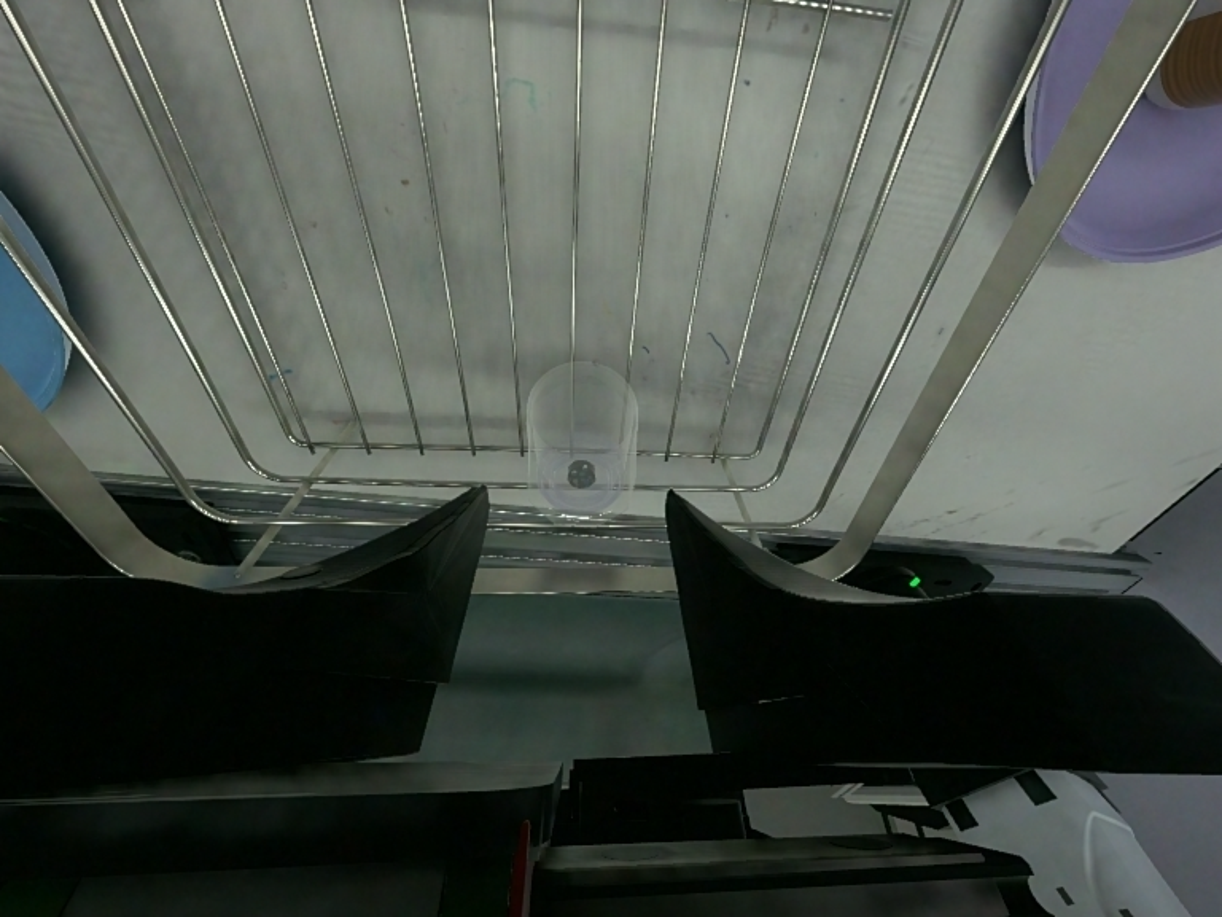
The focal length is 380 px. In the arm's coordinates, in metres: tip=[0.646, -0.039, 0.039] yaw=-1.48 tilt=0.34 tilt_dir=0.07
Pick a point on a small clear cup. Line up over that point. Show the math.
Small clear cup: pixel (572, 432)
Spot straight below the gripper: (575, 463)
Gap right in the image: about -0.002 m
Gap up in the image: about 0.011 m
Image right, in the arm's axes = (cos(yaw), sin(yaw)) = (cos(-1.48), sin(-1.48)) = (0.091, -0.996)
Image up, in the arm's axes = (-sin(yaw), cos(yaw)) = (0.996, 0.091)
Move = gap right * image right + gap up * image up = -0.002 * (0.091, -0.996) + 0.011 * (0.996, 0.091) = (0.011, 0.003) m
Goal = tip + move = (0.646, -0.039) + (0.011, 0.003) = (0.657, -0.036) m
Length of the move = sqrt(0.011^2 + 0.003^2) = 0.011 m
Lined up before moving (within 0.02 m)? 0.011 < 0.02, so yes
